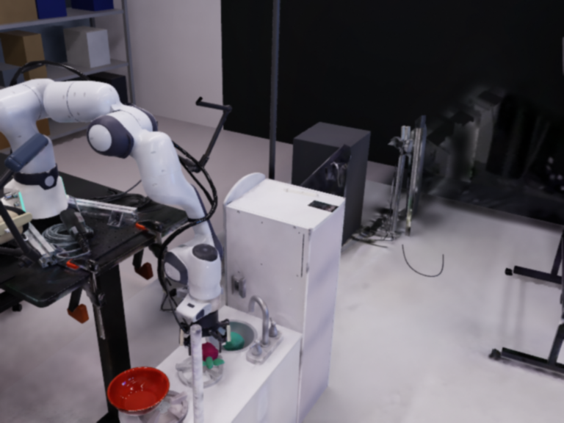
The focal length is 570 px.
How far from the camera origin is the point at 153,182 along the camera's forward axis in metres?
1.471

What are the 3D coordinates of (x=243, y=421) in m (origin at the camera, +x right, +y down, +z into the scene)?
(-0.107, 0.580, 1.566)

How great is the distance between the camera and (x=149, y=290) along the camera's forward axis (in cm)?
273.6

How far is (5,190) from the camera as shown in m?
1.740

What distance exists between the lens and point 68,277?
4.943 feet

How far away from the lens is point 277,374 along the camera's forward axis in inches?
67.64

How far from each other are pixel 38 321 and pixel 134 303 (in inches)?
16.41

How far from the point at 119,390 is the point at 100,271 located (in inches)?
12.66

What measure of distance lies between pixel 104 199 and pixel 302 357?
848 mm

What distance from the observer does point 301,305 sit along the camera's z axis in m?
1.769

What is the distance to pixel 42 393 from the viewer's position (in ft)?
6.984

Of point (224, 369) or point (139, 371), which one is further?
point (224, 369)

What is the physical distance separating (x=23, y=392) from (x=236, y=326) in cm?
92.0

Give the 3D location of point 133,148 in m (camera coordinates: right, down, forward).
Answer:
(-0.385, -0.163, 1.466)

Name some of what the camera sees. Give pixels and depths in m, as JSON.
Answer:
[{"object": "flat panel", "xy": [244, 184], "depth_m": 1.838}, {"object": "red bowl", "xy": [134, 393], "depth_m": 1.522}, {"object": "toy tap spout", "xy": [266, 333], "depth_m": 1.708}]

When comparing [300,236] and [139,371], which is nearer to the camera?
[139,371]

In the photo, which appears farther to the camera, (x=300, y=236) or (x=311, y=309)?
(x=311, y=309)

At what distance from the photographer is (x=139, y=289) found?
107.83 inches
